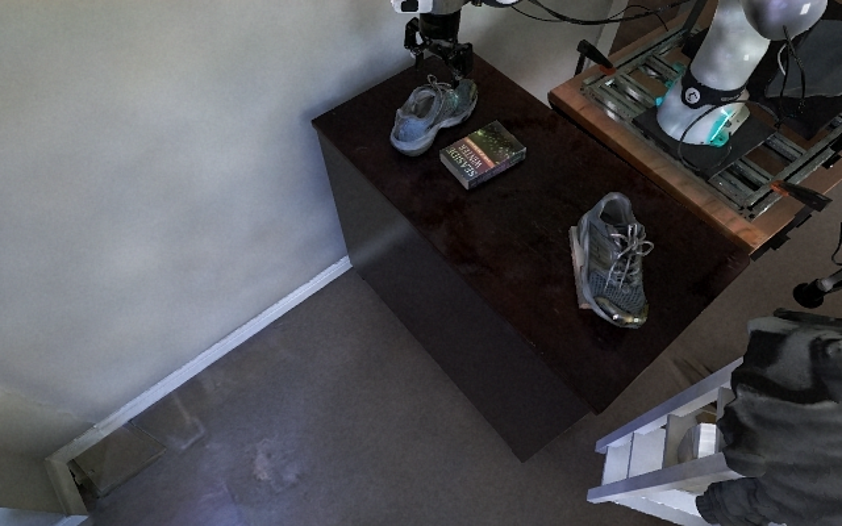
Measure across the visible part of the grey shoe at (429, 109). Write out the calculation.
Physical size ~ 12.1 cm
Edge pixels: (411, 93), (448, 127)
Apparent size = sqrt((448 - 411)**2 + (127 - 93)**2) = 50 px
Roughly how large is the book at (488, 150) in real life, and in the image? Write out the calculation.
Physical size ~ 17.0 cm
Edge pixels: (451, 172), (513, 136)
Apparent size = sqrt((513 - 451)**2 + (172 - 136)**2) = 72 px
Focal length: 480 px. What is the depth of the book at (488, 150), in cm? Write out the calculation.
Distance from the camera = focal length * physical size / apparent size = 480 * 17.0 / 72 = 113.3 cm
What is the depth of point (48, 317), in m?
1.126
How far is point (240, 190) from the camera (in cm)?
125.4
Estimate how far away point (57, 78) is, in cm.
81.8
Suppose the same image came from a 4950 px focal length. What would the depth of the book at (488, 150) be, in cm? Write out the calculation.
Distance from the camera = focal length * physical size / apparent size = 4950 * 17.0 / 72 = 1168.8 cm
